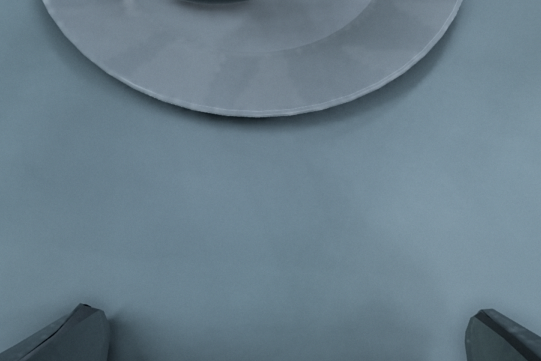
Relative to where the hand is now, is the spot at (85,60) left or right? Left, that's it.
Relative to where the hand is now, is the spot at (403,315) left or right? Right, that's it.
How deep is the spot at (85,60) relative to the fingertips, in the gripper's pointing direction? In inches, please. About 3.0 inches, forward only.
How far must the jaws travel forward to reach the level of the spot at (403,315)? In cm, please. Around 0.9 centimetres to go.
